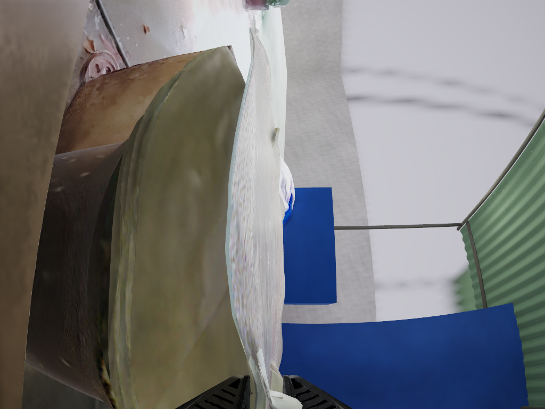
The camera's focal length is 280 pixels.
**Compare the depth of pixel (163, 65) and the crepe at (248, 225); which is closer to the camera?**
the crepe at (248, 225)

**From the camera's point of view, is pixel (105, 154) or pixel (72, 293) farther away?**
pixel (105, 154)

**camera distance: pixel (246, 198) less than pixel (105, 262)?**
yes

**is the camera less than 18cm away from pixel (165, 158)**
yes

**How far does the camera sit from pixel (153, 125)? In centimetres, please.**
~12.6cm

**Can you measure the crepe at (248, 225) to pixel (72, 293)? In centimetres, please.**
~15.3cm

